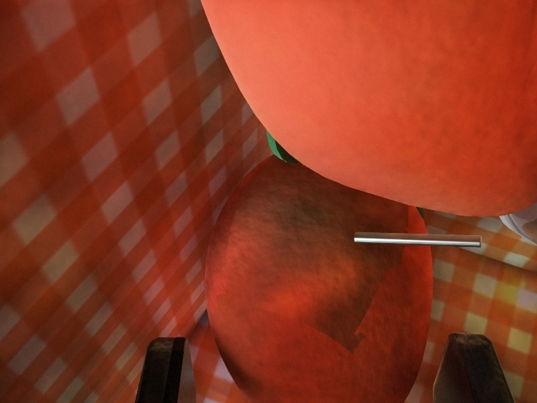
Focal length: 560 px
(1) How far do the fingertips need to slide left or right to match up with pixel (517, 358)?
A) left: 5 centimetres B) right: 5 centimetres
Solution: B)
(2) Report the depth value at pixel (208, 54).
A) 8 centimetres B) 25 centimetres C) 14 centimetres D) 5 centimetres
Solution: A)
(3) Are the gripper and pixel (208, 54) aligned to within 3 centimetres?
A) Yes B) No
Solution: B)
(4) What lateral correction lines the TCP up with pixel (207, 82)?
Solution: left: 2 centimetres
